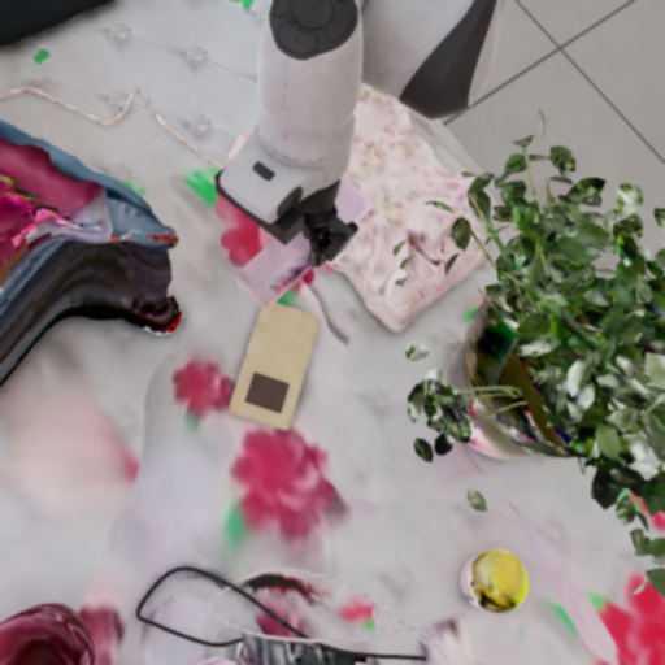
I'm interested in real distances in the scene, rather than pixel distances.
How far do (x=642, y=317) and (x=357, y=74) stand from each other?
0.343m

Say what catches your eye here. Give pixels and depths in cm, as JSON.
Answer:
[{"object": "leafy plant", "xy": [579, 390], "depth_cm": 73.0}, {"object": "beige rectangular slab", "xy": [276, 333], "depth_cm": 101.8}]

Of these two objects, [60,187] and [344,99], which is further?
[60,187]

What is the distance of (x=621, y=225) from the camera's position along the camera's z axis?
808 mm

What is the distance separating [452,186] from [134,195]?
428 millimetres

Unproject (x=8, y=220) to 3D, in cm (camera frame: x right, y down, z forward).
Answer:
(-28.2, -9.8, 71.3)

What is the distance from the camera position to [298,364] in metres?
1.011

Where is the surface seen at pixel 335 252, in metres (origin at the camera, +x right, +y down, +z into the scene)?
(0.003, -0.084, 0.862)

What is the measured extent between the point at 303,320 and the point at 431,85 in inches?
16.27

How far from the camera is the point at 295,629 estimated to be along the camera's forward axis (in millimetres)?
881

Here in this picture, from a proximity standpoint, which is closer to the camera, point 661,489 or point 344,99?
point 344,99

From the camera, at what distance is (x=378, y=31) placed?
2.253 feet

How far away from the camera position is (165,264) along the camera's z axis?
891 mm

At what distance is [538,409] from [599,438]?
0.248 m

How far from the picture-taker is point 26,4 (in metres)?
1.082

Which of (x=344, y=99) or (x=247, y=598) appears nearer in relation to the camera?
(x=344, y=99)

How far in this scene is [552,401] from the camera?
76.6cm

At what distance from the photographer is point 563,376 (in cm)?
76.3
